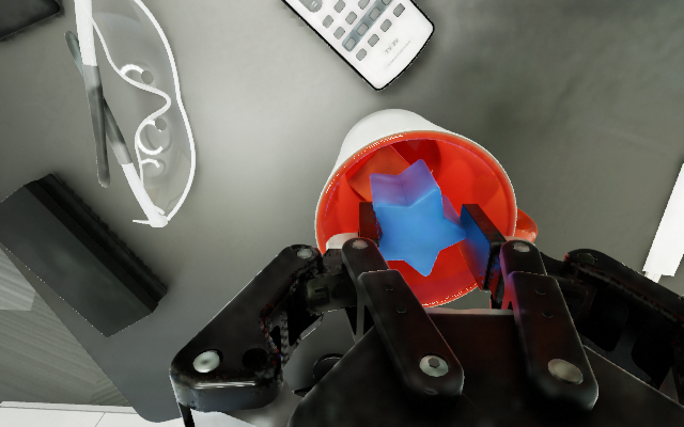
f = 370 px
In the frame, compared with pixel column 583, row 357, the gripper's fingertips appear higher.
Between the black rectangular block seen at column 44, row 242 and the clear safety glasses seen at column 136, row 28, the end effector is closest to the clear safety glasses.
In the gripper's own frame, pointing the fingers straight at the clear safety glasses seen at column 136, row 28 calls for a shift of 16.4 cm to the left and 8.0 cm up.
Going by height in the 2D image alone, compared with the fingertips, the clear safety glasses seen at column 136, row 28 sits higher.
